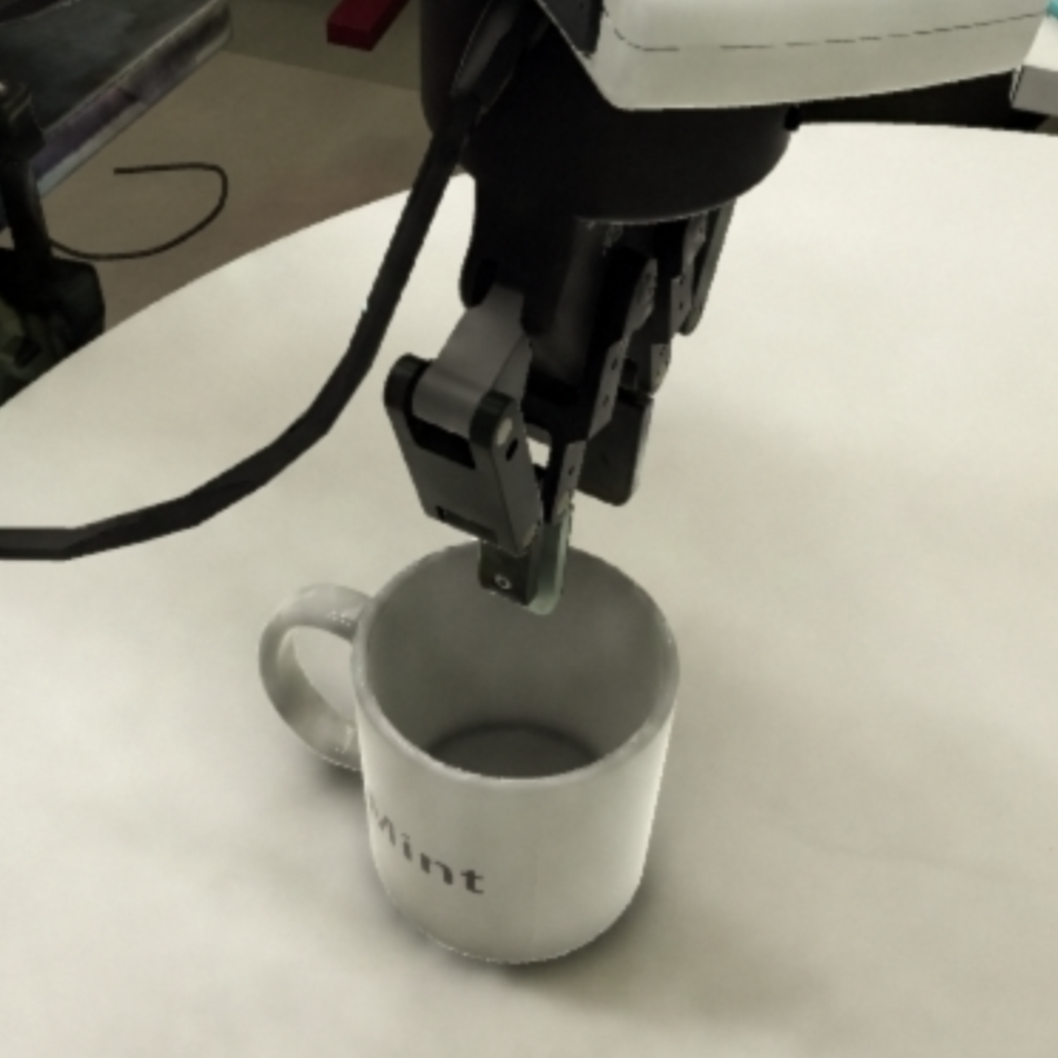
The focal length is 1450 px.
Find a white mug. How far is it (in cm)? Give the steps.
Location: (504, 701)
Endpoints: (409, 566), (622, 909)
Size in pixels = sqrt((622 - 409)^2 + (909 - 566)^2) = 404 px
True size: about 11.6 cm
Distance = focal length * true size / size in pixels = 1450 * 11.6 / 404 = 41.6 cm
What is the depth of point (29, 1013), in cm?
40.3
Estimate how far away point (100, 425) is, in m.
0.55
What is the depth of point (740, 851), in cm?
44.7
